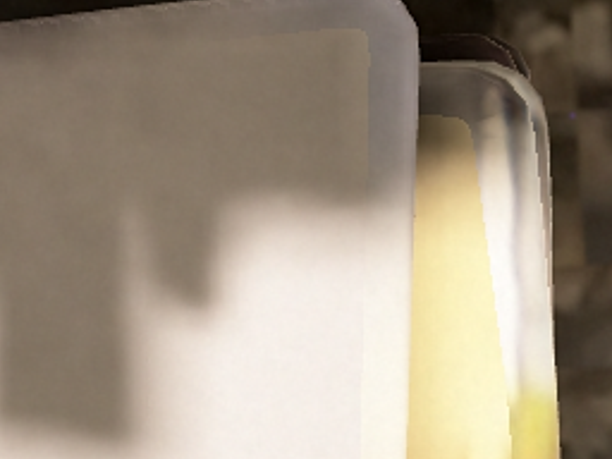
**Question:** Depth of the spot at x=476, y=237 from the viewer? I need it in centimeters. Answer in a sentence.
**Answer:** In camera coordinates, the spot at x=476, y=237 has a depth of 23.2 cm.

**Question:** What depth would a depth sensor at the camera report for the spot at x=319, y=237? I need it in centimeters. Answer in a sentence.
**Answer:** The spot at x=319, y=237 has a depth from the camera of 22.6 cm.

**Question:** Could you work out the distance between the spot at x=135, y=345 and the spot at x=476, y=237? I need it in centimeters. Answer in a sentence.
**Answer:** A string stretched from the spot at x=135, y=345 to the spot at x=476, y=237 would measure 4.7 cm.

**Question:** Judging from the image, how far is the spot at x=127, y=395 from the spot at x=390, y=113? I need it in centimeters. Answer in a sentence.
**Answer:** The straight-line distance between the spot at x=127, y=395 and the spot at x=390, y=113 is 5.1 cm.

**Question:** what is distance of the spot at x=135, y=345 to the camera
I need it in centimeters. Answer in a sentence.
**Answer:** Relative to the camera, the spot at x=135, y=345 sits at a depth of 23.1 cm.

**Question:** From where this photo was taken, how far away is the spot at x=5, y=457? I need it in centimeters. Answer in a sentence.
**Answer:** The photo places the spot at x=5, y=457 at a depth of 23.5 cm.

**Question:** The spot at x=390, y=113 — depth? I need it in centimeters. Answer in a sentence.
**Answer:** Looking through the camera, the spot at x=390, y=113 is about 22.5 cm away.

**Question:** I want to know how far the spot at x=106, y=108 is from the camera. I need it in centimeters. Answer in a sentence.
**Answer:** The depth of the spot at x=106, y=108 is 22.7 cm.

